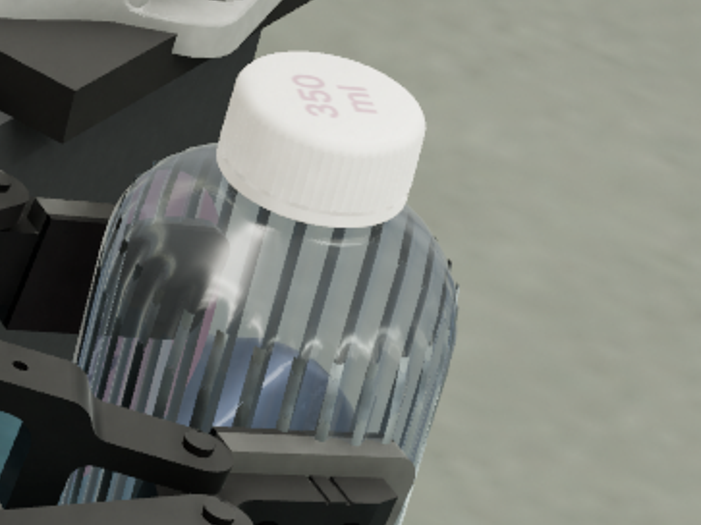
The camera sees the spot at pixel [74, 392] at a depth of 58.0 cm.
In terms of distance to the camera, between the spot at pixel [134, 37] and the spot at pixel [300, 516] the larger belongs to the spot at pixel [134, 37].
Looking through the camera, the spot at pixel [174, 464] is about 58.4 cm away.
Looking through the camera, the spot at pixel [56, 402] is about 57.7 cm away.
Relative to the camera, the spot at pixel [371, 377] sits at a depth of 60.8 cm.
